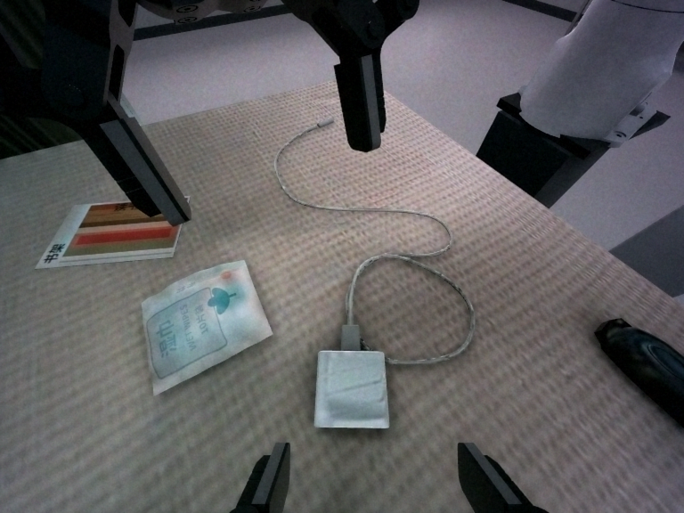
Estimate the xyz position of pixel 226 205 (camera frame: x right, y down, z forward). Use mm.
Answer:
(-144, -64, 314)

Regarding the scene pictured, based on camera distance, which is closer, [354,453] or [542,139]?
[354,453]

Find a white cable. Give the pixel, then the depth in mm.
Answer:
(363, 265), 255 mm

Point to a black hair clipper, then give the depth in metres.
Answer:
(638,357), 0.196 metres

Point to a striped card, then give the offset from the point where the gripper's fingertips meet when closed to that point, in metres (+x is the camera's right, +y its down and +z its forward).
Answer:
(77, 244), offset (-0.310, -0.118, 0.146)

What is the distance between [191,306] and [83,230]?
0.192m

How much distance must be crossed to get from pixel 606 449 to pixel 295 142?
45.9cm

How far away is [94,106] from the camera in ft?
0.238

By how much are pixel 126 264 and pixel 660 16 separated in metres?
0.637

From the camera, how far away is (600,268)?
26.7 cm

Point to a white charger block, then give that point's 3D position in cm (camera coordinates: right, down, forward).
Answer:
[337, 405], at (-0.3, 10.4, 17.5)

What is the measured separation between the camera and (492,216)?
305mm

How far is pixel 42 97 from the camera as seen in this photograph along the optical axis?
7.0 cm

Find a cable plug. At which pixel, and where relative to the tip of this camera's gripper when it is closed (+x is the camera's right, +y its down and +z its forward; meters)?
(351, 343), offset (-0.009, -0.033, 0.074)

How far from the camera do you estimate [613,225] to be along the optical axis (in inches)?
48.41

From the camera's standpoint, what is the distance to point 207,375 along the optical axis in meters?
0.210

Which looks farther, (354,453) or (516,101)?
(516,101)

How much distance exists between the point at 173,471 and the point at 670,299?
0.461 meters

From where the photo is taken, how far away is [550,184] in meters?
0.433

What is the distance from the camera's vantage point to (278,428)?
0.190 m

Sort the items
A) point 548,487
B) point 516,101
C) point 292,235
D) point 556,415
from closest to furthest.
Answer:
point 548,487
point 556,415
point 292,235
point 516,101

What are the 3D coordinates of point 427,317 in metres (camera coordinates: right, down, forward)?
(0.081, 0.058, 0.237)
